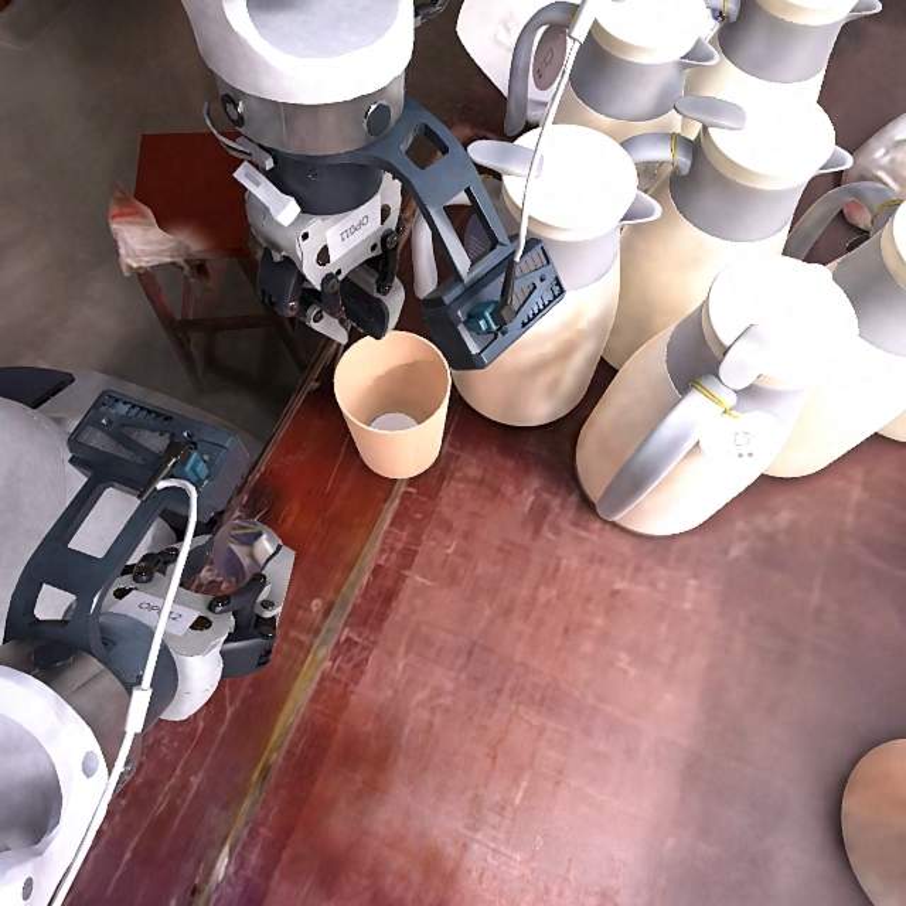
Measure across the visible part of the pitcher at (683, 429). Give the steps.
Real size ≈ 12.9 cm
Opposite edges: (612, 380), (755, 479)
Apparent size = sqrt((755 - 612)^2 + (479 - 380)^2) = 174 px
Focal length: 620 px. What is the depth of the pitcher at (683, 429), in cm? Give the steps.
Depth = focal length * real size / apparent size = 620 * 12.9 / 174 = 46.0 cm
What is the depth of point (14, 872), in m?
0.170
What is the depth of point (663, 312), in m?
0.538
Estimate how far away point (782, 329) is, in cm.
36.9
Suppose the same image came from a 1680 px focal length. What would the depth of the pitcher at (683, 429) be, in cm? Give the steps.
Depth = focal length * real size / apparent size = 1680 * 12.9 / 174 = 124.6 cm
